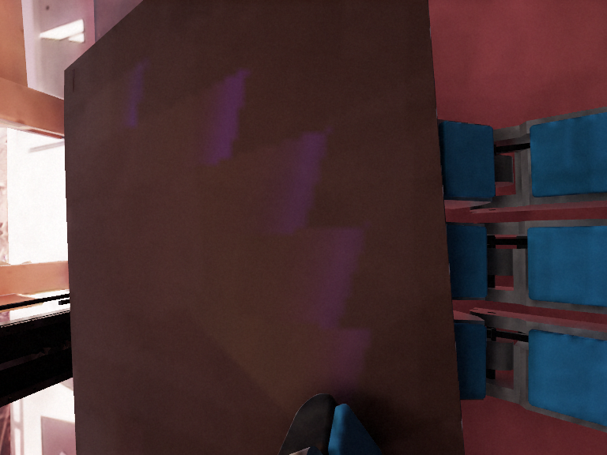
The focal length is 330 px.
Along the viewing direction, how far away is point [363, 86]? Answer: 10.7 centimetres
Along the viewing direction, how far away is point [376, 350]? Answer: 10.6 centimetres
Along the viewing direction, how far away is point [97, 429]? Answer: 22.2 centimetres
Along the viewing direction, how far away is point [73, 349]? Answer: 24.3 centimetres
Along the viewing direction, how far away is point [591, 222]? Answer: 9.5 centimetres
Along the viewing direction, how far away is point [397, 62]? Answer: 10.1 centimetres
